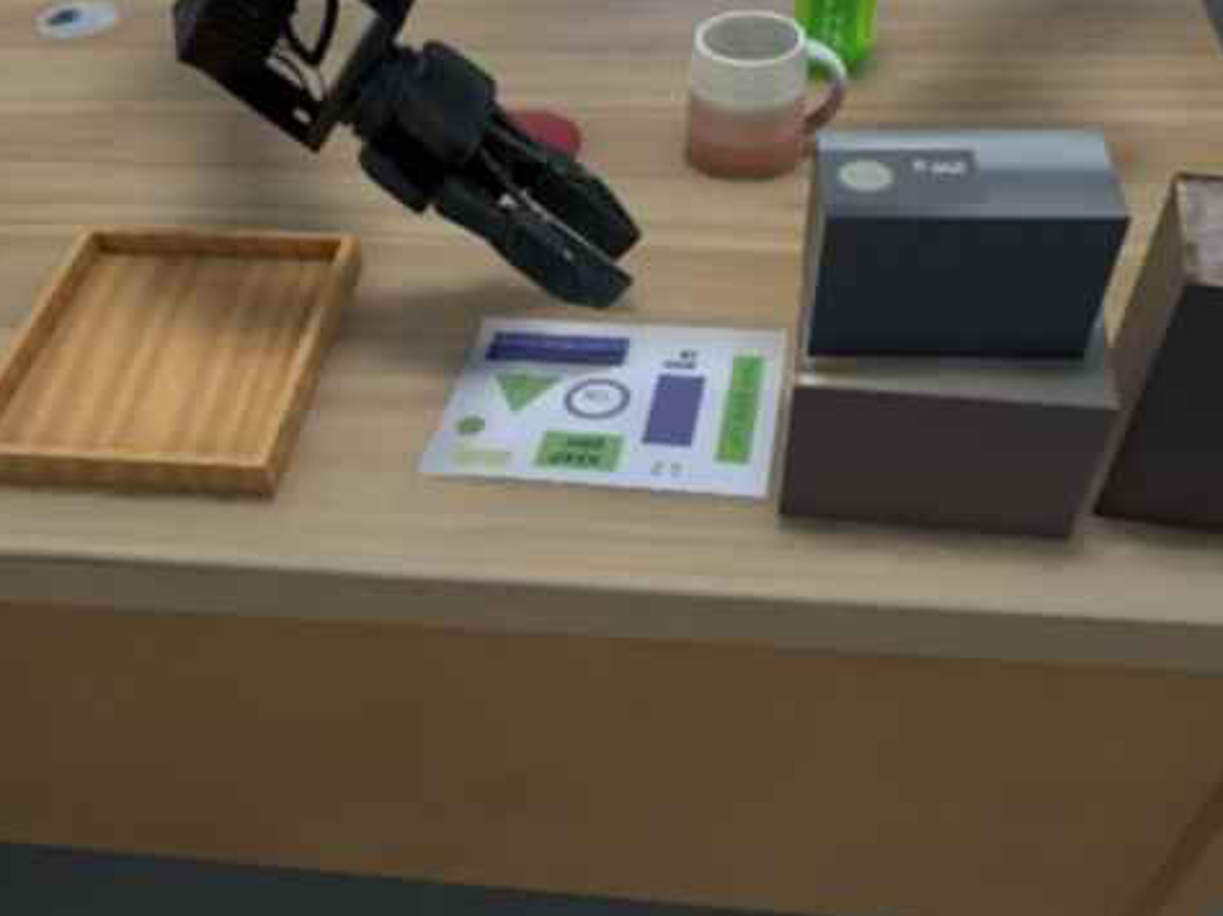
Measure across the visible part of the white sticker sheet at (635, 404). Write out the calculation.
Real size ≈ 19.4 cm
Endpoints: (451, 391), (775, 415)
Size in pixels = √((775 − 451)² + (415 − 391)²) = 325 px
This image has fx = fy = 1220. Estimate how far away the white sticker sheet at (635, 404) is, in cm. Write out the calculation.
Distance from the camera = focal length × real size / size in pixels = 1220 × 19.4 / 325 = 72.8 cm
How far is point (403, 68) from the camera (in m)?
0.643
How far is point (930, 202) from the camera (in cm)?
54.4
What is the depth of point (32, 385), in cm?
74.8
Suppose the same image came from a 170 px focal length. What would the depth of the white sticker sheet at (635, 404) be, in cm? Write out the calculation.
Distance from the camera = focal length × real size / size in pixels = 170 × 19.4 / 325 = 10.1 cm
